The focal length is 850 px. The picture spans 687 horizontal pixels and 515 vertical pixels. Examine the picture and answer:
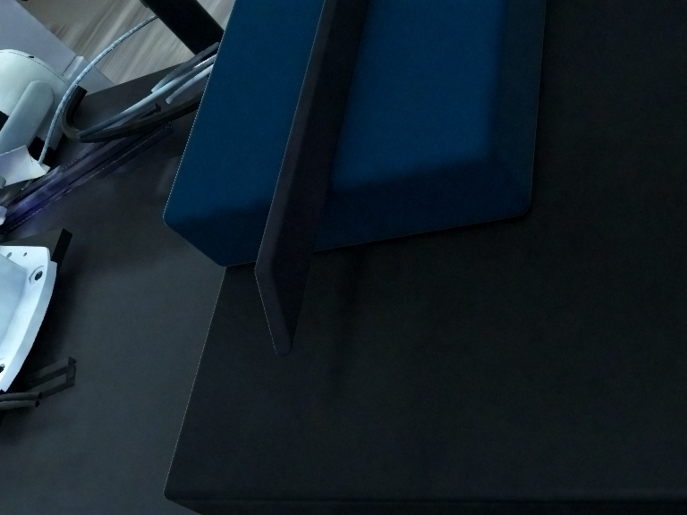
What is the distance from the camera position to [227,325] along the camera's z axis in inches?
16.95

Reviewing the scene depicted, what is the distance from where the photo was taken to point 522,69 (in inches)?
14.78

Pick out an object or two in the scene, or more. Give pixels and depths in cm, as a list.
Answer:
- thin black slab (331, 54): 38.0 cm

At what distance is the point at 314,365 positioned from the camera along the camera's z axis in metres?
0.39

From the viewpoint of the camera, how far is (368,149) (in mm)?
363

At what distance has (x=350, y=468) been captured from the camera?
347 millimetres

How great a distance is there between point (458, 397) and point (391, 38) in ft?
0.55

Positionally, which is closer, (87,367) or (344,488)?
(344,488)

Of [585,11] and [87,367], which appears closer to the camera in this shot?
[585,11]

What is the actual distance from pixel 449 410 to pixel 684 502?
0.10 metres

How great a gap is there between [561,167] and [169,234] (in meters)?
0.39

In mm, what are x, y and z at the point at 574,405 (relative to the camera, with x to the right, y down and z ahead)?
(84, 54, 307)

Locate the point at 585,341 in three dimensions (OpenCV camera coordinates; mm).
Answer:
(91, 32, 318)

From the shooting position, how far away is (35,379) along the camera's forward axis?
66.0cm

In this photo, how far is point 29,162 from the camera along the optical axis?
2.607 ft

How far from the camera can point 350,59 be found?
393mm

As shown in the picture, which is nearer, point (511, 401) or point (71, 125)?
point (511, 401)

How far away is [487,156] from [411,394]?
10.1 centimetres
